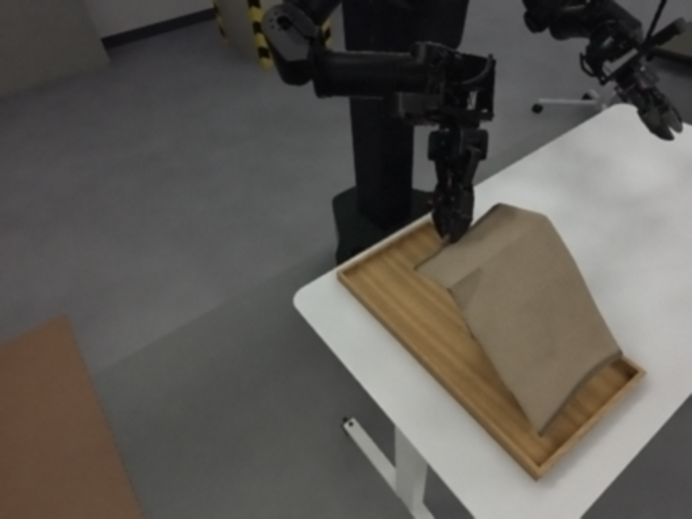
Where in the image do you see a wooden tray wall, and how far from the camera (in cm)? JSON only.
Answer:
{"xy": [526, 464], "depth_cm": 62.4}

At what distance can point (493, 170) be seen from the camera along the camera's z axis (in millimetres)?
2465

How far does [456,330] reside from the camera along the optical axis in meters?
0.805

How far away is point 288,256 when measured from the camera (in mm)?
2111

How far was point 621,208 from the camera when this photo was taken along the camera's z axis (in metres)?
1.007

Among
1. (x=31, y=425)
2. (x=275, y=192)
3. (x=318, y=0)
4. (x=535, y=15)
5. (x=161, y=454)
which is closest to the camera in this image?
(x=318, y=0)

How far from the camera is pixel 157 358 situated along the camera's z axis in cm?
175.8

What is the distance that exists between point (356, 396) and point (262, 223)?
108.8 centimetres

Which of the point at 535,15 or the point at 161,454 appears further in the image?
the point at 161,454

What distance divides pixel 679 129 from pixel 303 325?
1.367 m

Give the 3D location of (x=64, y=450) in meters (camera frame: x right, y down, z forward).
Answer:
(-0.973, 0.660, 1.519)

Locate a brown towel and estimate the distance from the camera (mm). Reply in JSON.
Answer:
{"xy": [519, 275], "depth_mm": 654}

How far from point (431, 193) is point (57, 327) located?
67.25 inches

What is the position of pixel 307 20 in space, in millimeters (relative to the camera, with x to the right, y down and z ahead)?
(-64, -397, 732)

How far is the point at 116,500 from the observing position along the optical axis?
139.3 cm

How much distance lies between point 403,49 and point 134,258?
1678 millimetres

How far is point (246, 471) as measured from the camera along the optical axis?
1.432 meters

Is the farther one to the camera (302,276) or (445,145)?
(302,276)

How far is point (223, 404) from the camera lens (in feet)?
5.249
